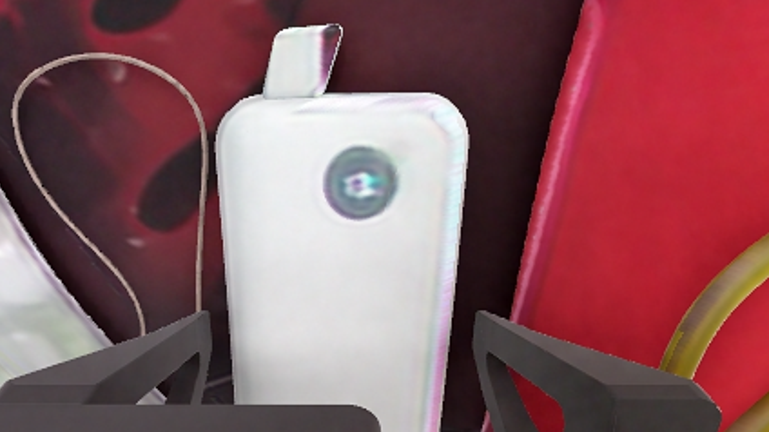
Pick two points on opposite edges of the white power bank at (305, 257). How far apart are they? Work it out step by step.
Physical size ≈ 7.0 cm
Edges: (223, 250), (456, 272)
Size in pixels = sqrt((456 - 223)^2 + (272 - 250)^2) = 234 px
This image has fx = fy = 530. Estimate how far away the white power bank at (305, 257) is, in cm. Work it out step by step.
Depth = focal length * physical size / size in pixels = 530 * 7.0 / 234 = 15.9 cm
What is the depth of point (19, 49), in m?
0.155
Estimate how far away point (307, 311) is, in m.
0.162
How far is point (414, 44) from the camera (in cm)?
15.3
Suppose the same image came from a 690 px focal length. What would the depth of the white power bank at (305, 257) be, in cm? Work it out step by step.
Depth = focal length * physical size / size in pixels = 690 * 7.0 / 234 = 20.6 cm
